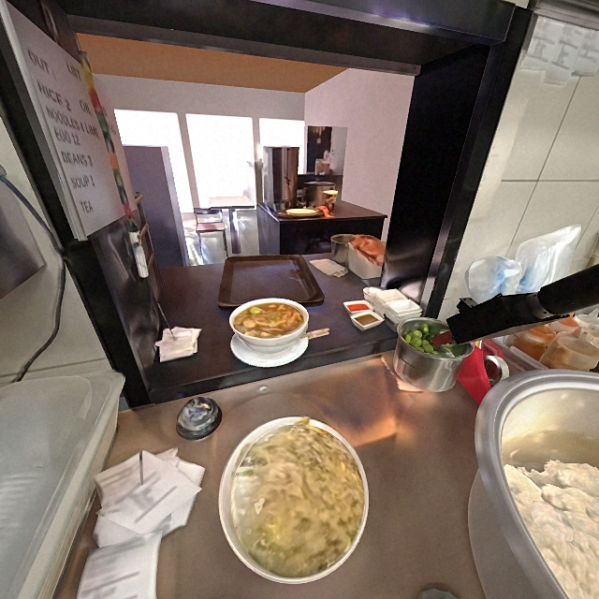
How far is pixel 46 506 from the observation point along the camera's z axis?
0.307 metres

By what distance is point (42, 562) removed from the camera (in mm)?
256

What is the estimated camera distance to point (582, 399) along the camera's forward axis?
401mm

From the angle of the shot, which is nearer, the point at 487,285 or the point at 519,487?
the point at 519,487

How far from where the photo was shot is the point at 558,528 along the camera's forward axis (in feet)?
1.043

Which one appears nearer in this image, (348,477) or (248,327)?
(348,477)

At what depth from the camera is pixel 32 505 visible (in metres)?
0.298

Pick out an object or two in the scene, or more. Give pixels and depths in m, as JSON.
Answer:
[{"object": "food", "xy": [301, 476], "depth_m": 0.364}, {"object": "white order slips", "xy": [138, 501], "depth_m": 0.371}, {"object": "large rectangular container", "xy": [39, 577], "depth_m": 0.247}]

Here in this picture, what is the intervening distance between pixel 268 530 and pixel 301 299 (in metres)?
0.629

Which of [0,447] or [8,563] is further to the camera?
[0,447]

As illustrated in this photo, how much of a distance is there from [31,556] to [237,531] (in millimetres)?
212

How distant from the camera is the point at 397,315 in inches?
27.54

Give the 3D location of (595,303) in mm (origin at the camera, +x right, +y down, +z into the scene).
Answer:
(350, 5, 310)

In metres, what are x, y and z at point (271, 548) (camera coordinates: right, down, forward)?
(-0.033, 0.295, 0.311)

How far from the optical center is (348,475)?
37.7 cm

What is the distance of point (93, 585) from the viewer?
0.983 ft

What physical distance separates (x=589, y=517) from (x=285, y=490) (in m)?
0.411

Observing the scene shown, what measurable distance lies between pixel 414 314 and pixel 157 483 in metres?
0.660
